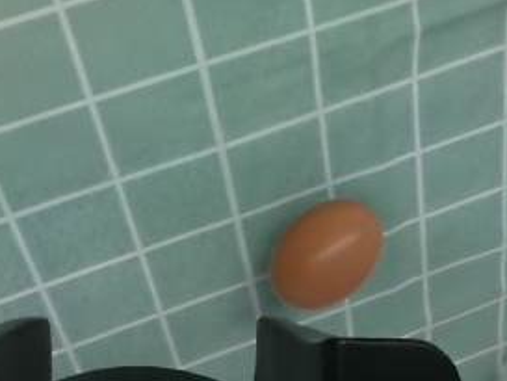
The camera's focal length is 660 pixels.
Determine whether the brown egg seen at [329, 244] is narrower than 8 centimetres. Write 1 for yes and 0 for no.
1
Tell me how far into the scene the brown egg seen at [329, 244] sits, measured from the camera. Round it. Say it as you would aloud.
twenty-eight centimetres
